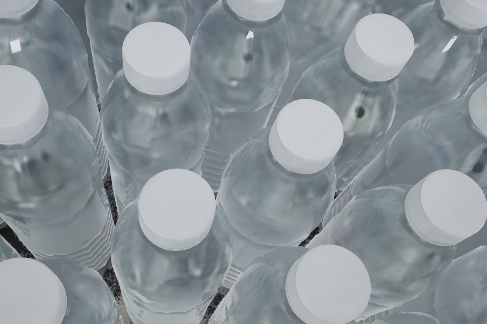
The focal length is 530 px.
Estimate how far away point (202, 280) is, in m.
0.221
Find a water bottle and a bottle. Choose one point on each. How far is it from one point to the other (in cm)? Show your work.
Water bottle: pixel (35, 142), depth ≈ 21.1 cm
Bottle: pixel (151, 251), depth ≈ 20.8 cm
Offset across the image ≈ 6.4 cm
Depth offset = 21.1 - 20.8 = 0.3 cm
Distance = √(offset across the image² + depth offset²) = √(6.4² + 0.3²) = 6.4 cm
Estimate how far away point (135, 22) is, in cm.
27.0
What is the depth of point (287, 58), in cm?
27.8
